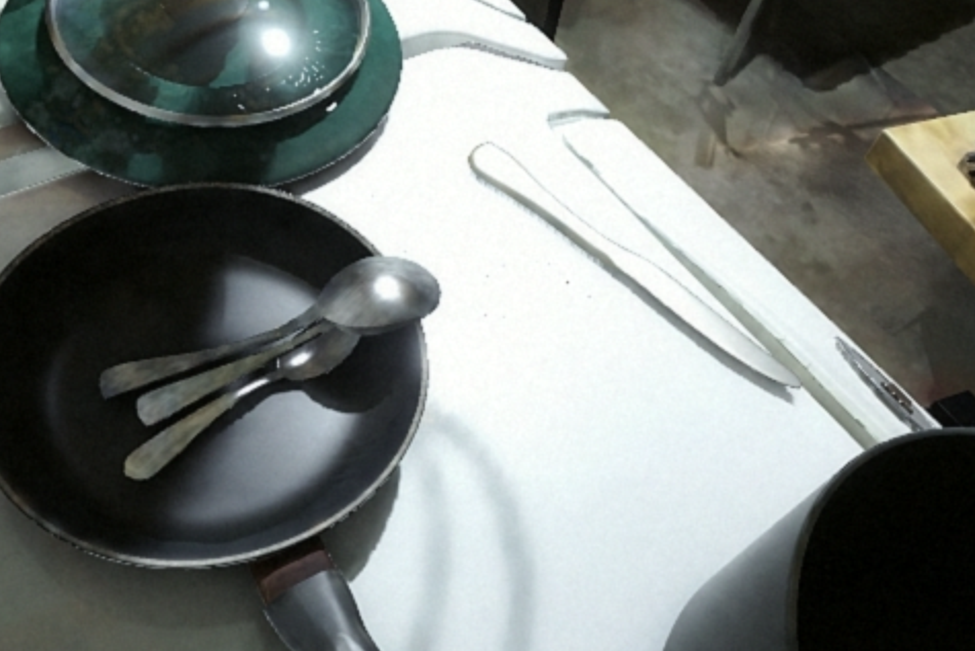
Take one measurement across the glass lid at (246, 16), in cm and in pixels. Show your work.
Physical size ~ 19.0 cm
Opposite edges: (45, 16), (371, 16)
Apparent size = 371 - 45 = 326 px
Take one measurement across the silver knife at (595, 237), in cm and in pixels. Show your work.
Physical size ~ 22.5 cm
Opposite edges: (472, 149), (802, 384)
Apparent size = sqrt((802 - 472)**2 + (384 - 149)**2) = 405 px
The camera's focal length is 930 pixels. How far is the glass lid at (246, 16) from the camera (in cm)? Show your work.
Depth = focal length * physical size / apparent size = 930 * 19.0 / 326 = 54.2 cm
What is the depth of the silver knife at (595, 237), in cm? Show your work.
Depth = focal length * physical size / apparent size = 930 * 22.5 / 405 = 51.7 cm
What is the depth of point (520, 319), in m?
0.495
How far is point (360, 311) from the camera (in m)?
0.433
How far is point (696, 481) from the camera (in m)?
0.449
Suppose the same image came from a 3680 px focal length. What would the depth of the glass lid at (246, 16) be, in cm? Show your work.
Depth = focal length * physical size / apparent size = 3680 * 19.0 / 326 = 214.5 cm
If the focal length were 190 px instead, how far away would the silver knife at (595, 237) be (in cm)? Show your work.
Depth = focal length * physical size / apparent size = 190 * 22.5 / 405 = 10.6 cm
